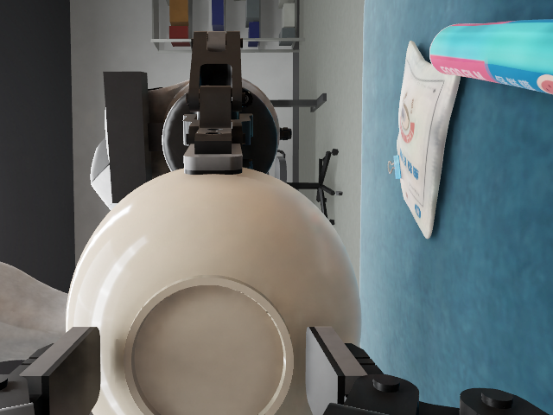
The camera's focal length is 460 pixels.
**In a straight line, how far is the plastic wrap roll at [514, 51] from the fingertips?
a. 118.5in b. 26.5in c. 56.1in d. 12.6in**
d

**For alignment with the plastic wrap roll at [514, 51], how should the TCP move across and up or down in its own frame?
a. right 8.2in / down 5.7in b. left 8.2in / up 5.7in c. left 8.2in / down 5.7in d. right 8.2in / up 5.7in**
d

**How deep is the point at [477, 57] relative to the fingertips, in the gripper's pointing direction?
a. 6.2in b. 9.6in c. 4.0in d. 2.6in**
b

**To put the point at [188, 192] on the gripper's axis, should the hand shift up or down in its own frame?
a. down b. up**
b

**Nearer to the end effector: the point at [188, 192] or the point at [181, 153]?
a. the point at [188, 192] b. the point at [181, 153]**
a

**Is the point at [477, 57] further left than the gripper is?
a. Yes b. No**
b

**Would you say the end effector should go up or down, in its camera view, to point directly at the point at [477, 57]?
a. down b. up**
b

